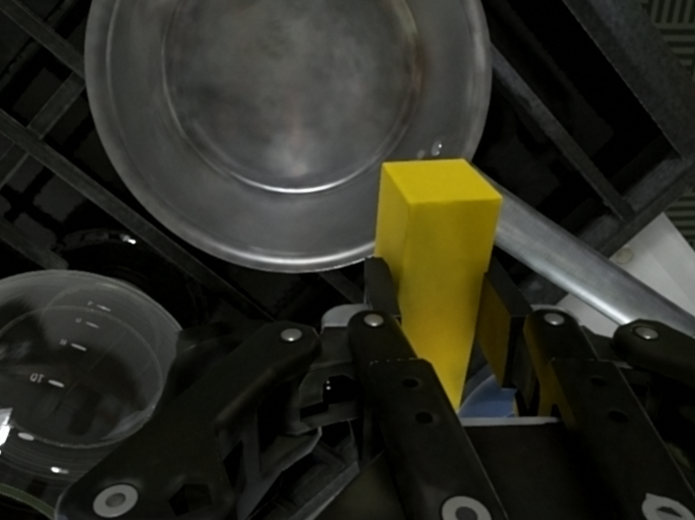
lens-to-spot at <406, 16> distance - 26.8cm
estimated depth of the spot at <656, 505> - 7.2cm
the spot at <578, 198> depth value - 37.2cm
